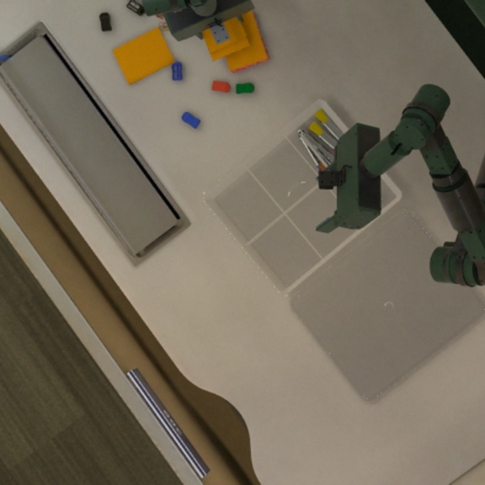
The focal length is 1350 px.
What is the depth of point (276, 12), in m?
2.608
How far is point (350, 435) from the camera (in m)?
2.575
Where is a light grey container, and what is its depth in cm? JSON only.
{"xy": [363, 336], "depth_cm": 256.6}
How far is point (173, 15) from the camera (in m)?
2.415
